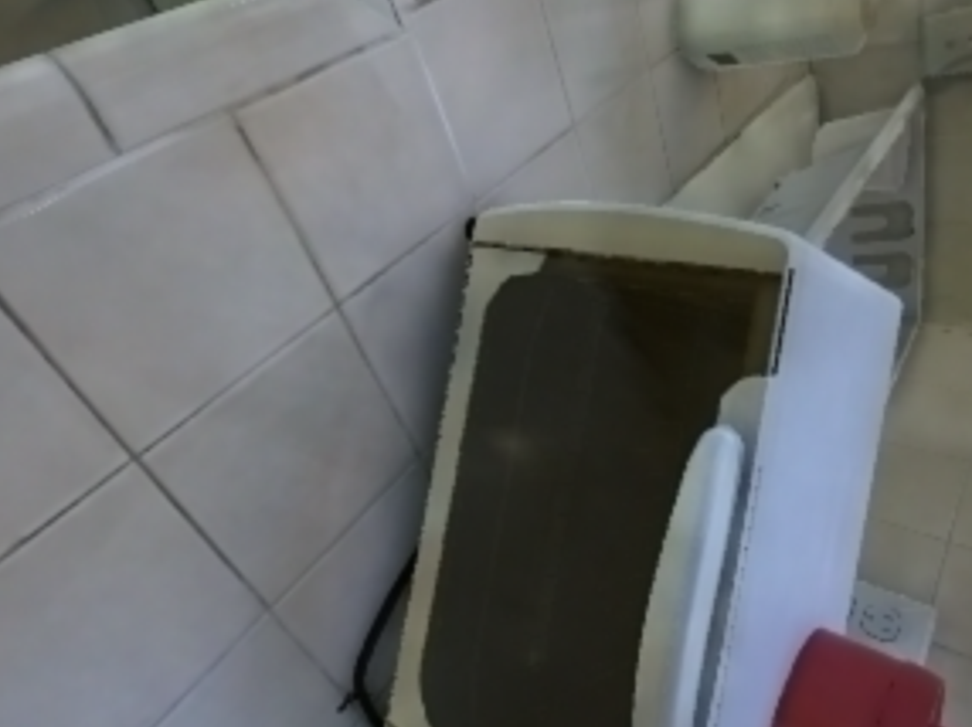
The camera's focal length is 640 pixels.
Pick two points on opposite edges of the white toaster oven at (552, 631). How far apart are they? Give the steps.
Actual size ≈ 19.9 cm
Edge pixels: (408, 606), (787, 673)
Size in pixels = √((787 − 408)² + (673 − 606)²) = 385 px
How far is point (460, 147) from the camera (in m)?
0.381
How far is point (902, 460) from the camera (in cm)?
72.2
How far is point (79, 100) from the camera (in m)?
0.238
